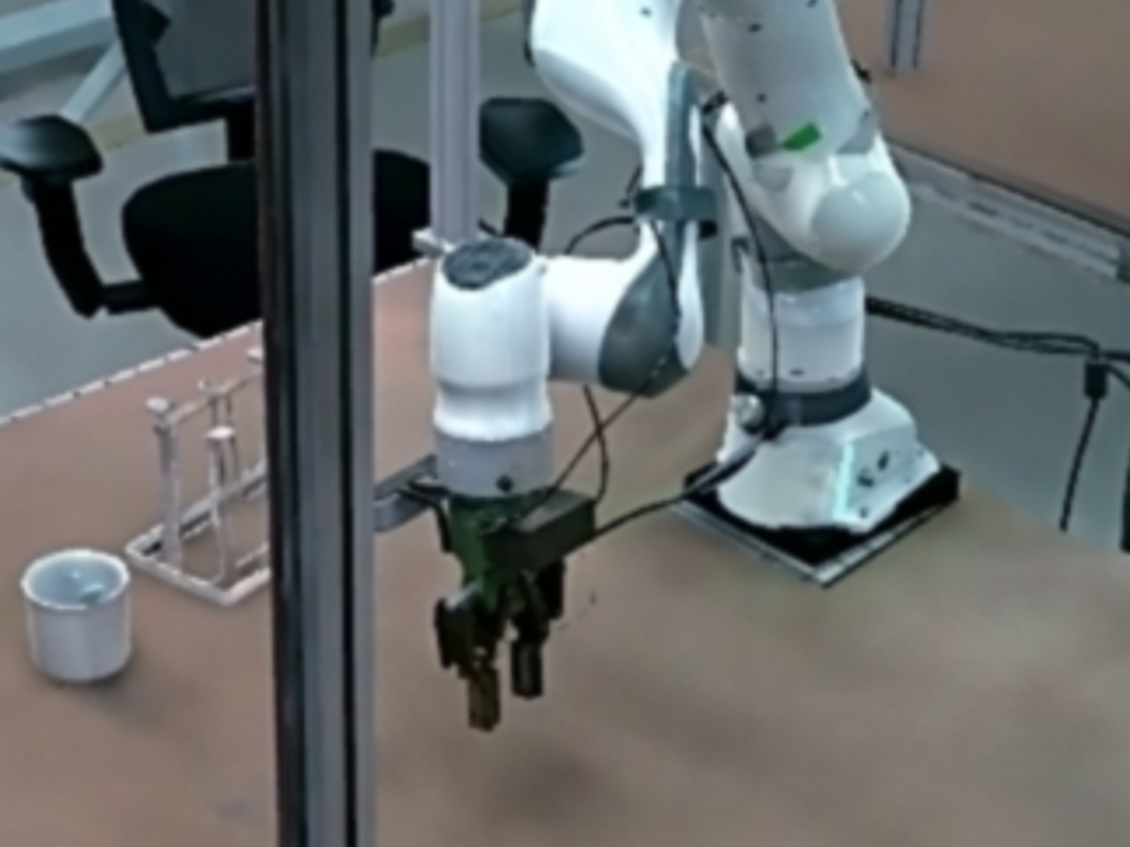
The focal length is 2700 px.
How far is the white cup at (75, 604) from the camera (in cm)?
251.6
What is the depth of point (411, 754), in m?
2.299
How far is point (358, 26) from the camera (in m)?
1.277
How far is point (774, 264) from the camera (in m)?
2.457
